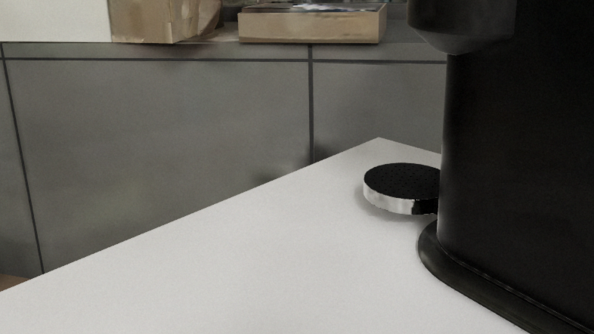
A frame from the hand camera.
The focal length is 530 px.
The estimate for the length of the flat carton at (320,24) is 13.6 in.
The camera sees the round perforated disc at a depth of 20.5 in.
